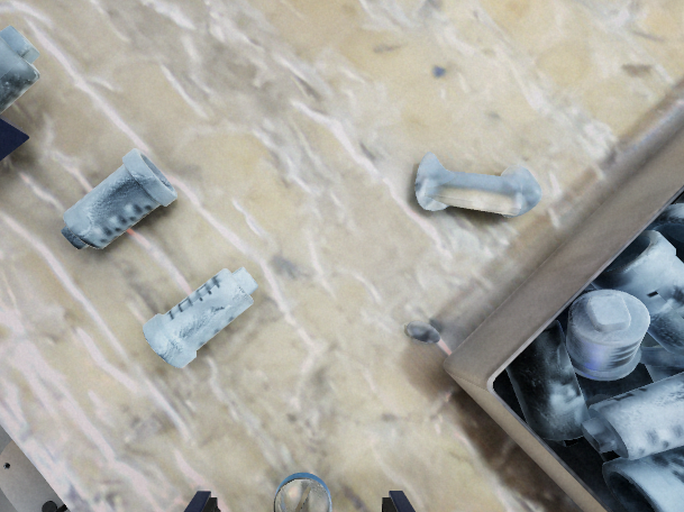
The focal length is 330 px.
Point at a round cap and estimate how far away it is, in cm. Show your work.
Location: (312, 509)
Edge pixels: (274, 505), (331, 505)
Size in the image = 331 - 274 = 57 px
Actual size ≈ 1.8 cm
Depth = focal length · actual size / size in the image = 330 · 1.8 / 57 = 10.4 cm
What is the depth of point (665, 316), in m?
0.078
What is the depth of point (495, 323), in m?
0.099
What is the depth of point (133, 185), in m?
0.096
